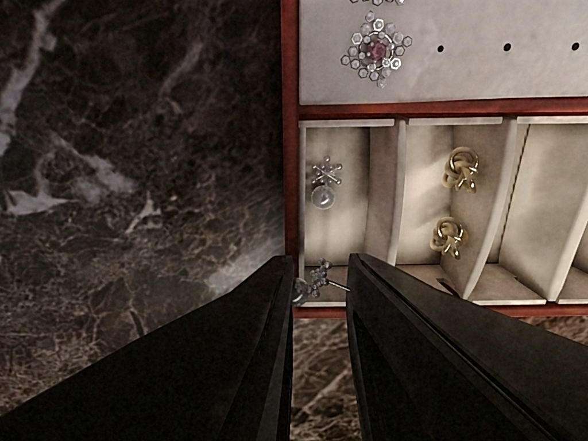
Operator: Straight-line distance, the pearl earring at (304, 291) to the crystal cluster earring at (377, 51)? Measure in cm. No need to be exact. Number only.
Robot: 6
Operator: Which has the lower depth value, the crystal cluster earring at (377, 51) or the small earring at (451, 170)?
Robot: crystal cluster earring
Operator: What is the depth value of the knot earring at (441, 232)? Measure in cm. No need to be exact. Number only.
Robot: 11
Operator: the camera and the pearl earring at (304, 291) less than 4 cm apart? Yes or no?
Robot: no
